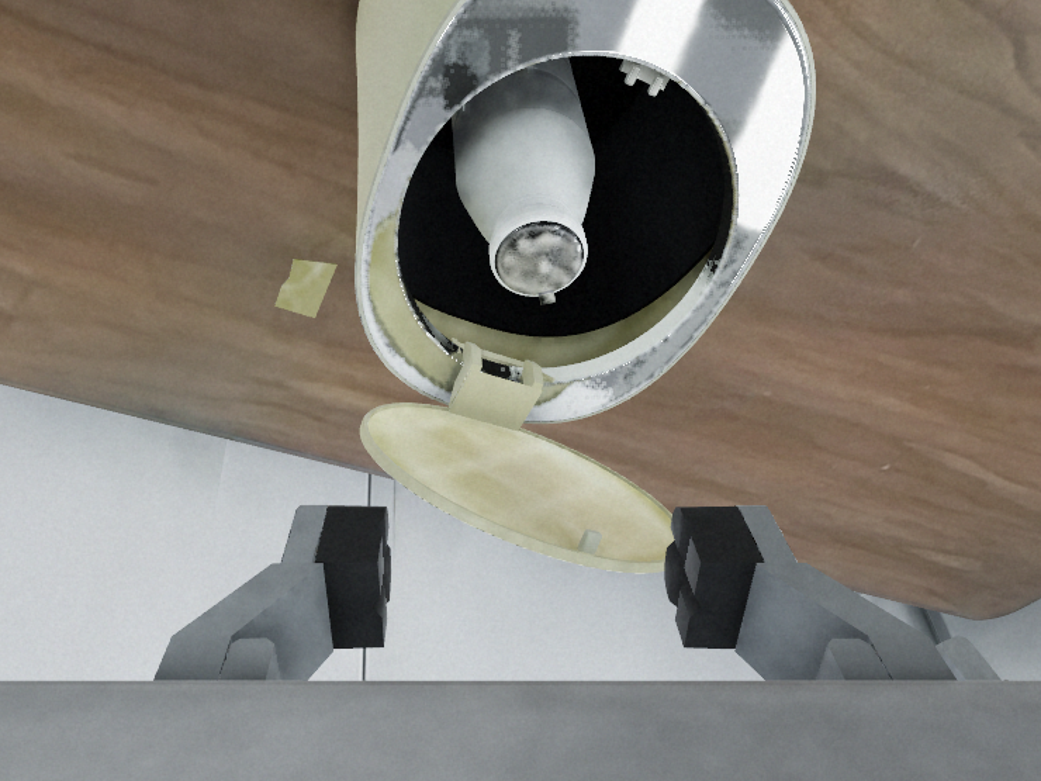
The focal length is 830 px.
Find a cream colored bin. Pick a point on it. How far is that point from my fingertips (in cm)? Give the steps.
Where the fingertips would meet: pixel (528, 533), depth ≈ 14.3 cm
Cream colored bin: pixel (481, 455), depth ≈ 24.5 cm
Forward = object depth - fingertip depth = 24.5 - 14.3 = 10.2 cm
Right of the fingertips ≈ -0.6 cm
Down from the fingertips ≈ -1.6 cm
Distance = √(forward² + right² + down²) = √(10.2² + (-0.6)² + (-1.6)²) = 10.3 cm
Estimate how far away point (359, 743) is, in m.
0.08
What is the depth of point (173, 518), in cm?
59.0
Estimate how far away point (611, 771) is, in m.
0.08
